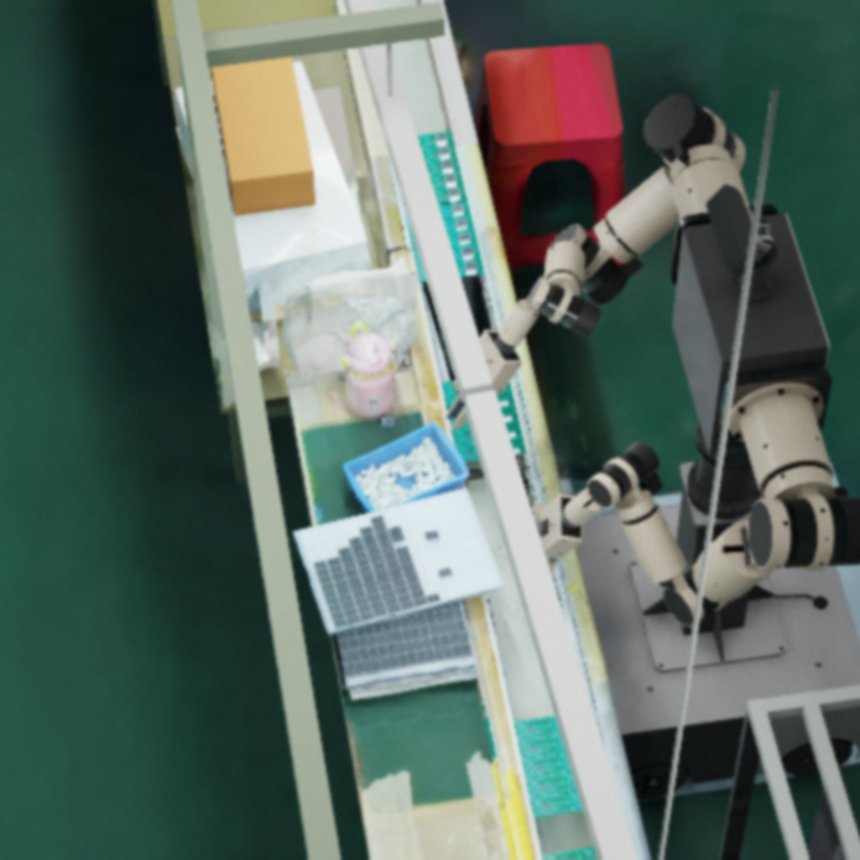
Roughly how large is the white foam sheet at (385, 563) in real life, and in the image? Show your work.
True size ≈ 31.8 cm
Edge pixels: (309, 584), (485, 537)
Apparent size = √((485 − 309)² + (584 − 537)²) = 182 px
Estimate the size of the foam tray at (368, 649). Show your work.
True size ≈ 21.7 cm
Edge pixels: (342, 655), (467, 634)
Apparent size = √((467 − 342)² + (655 − 634)²) = 127 px
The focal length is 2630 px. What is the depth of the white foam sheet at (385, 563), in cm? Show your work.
Distance = focal length × true size / apparent size = 2630 × 31.8 / 182 = 459.5 cm
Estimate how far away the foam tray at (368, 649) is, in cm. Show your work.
Distance = focal length × true size / apparent size = 2630 × 21.7 / 127 = 449.4 cm
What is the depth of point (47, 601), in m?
5.53
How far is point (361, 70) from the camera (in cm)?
535.9
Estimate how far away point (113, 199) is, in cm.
617.0
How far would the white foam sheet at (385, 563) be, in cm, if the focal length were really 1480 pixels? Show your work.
Distance = focal length × true size / apparent size = 1480 × 31.8 / 182 = 258.6 cm
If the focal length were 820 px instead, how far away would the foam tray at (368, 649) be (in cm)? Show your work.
Distance = focal length × true size / apparent size = 820 × 21.7 / 127 = 140.1 cm
